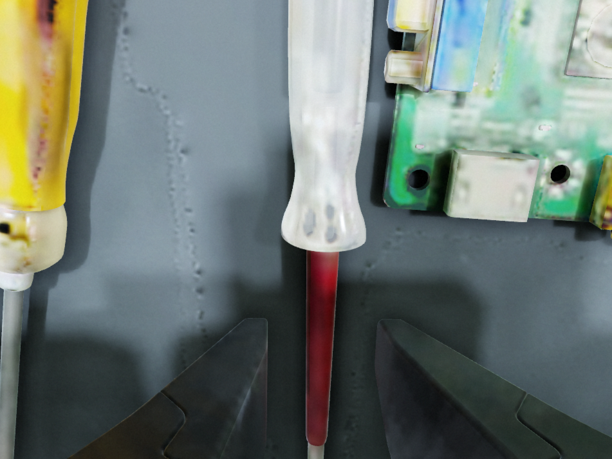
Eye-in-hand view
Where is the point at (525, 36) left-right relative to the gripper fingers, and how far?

right 1.4 in

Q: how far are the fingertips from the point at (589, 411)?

2.5 in

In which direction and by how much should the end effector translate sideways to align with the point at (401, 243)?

right 0.6 in

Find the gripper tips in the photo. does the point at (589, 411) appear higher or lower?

lower

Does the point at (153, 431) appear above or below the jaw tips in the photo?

below

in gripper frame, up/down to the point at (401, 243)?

up 0.6 in

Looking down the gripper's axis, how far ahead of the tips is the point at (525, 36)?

0.3 in

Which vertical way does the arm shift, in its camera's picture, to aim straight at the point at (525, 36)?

up

